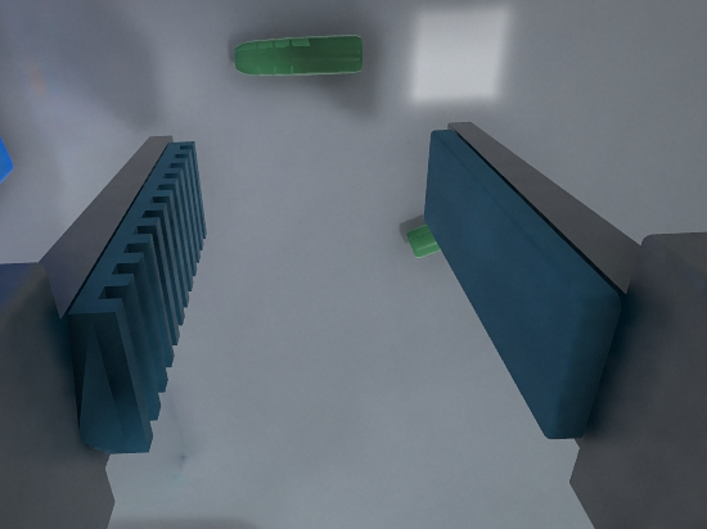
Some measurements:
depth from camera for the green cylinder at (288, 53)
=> around 10 centimetres
